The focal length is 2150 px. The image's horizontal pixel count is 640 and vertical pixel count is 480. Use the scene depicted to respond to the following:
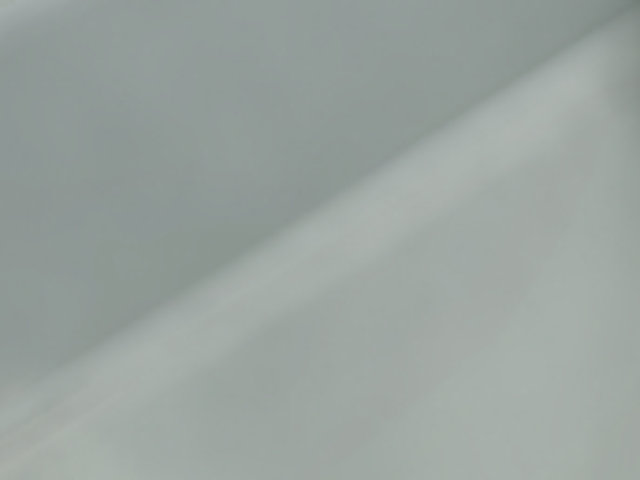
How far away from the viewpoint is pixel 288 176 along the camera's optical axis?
240 millimetres

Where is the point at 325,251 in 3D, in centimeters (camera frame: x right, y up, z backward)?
(0.1, -0.1, -25.2)

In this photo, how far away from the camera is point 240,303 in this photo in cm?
25.2

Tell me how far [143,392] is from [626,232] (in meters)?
0.059

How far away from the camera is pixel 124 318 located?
247 mm

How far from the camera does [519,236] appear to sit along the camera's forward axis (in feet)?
0.815

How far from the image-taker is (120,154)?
0.721ft

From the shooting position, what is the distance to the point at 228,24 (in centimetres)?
21.0

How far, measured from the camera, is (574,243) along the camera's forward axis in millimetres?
247

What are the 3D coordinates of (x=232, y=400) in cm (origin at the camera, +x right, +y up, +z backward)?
(-1.0, -1.8, -24.9)

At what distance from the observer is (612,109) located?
251mm

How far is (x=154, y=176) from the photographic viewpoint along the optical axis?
22.6 cm

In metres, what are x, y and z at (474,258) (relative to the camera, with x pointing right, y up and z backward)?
(0.018, -0.002, -0.249)
